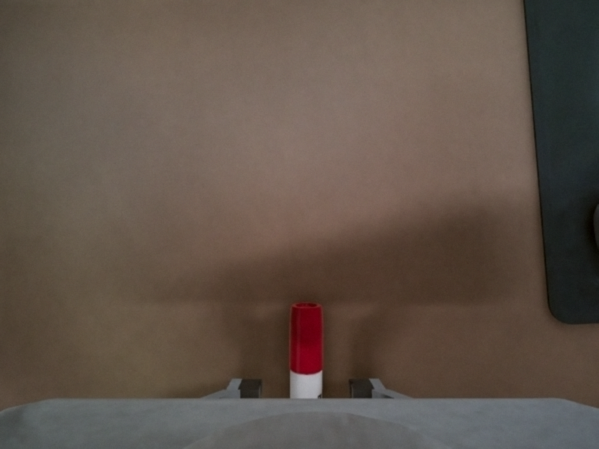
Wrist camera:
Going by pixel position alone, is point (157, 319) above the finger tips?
yes

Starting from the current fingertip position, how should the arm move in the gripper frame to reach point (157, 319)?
left by 0.077 m; up by 0.035 m; forward by 0.007 m

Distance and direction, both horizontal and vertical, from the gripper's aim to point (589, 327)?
right by 0.146 m; up by 0.031 m

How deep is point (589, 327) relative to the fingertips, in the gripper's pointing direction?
about 0.006 m

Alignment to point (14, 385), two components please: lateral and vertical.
left by 0.150 m; up by 0.001 m

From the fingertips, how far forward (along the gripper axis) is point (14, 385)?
about 0.008 m

